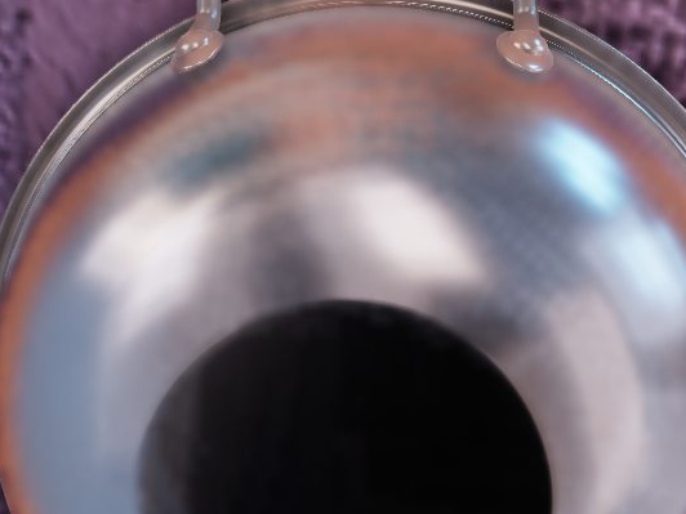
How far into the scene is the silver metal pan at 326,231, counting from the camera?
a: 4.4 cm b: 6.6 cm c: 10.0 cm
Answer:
c: 10.0 cm
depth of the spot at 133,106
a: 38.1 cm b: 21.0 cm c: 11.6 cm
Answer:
c: 11.6 cm
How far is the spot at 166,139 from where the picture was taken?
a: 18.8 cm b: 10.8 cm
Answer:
b: 10.8 cm
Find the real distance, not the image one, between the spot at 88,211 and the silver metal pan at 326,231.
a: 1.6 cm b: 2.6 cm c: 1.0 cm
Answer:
b: 2.6 cm
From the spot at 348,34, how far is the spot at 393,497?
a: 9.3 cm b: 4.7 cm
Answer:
b: 4.7 cm
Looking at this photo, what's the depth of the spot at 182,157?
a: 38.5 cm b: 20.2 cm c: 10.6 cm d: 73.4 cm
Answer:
c: 10.6 cm
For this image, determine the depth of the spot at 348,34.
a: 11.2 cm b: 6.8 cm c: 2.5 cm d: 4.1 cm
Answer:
a: 11.2 cm
